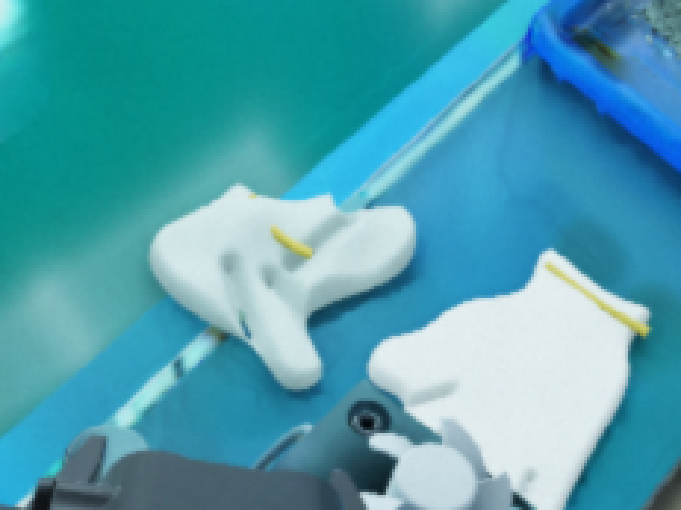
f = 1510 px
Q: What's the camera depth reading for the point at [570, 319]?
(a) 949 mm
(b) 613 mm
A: a
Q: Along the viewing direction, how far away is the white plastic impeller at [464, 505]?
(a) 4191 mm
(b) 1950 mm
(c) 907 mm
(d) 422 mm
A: d
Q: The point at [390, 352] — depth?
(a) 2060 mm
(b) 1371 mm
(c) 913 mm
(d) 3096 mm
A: c
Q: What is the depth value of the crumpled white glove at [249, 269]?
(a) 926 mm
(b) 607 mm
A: a
